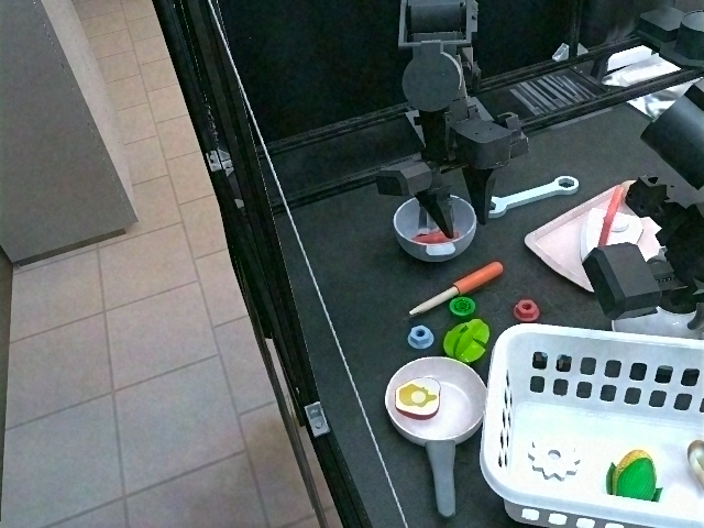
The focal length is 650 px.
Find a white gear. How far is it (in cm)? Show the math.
Position in the image: (552, 469)
Edges: (528, 453), (579, 460)
Apparent size = sqrt((579 - 528)^2 + (460 - 453)^2) = 51 px
True size ≈ 5.3 cm
Depth = focal length * true size / apparent size = 650 * 5.3 / 51 = 67.5 cm
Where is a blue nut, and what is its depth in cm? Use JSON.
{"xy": [416, 341], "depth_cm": 84.0}
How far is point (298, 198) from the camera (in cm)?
108.8
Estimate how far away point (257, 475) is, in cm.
158.8
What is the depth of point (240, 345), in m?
1.907
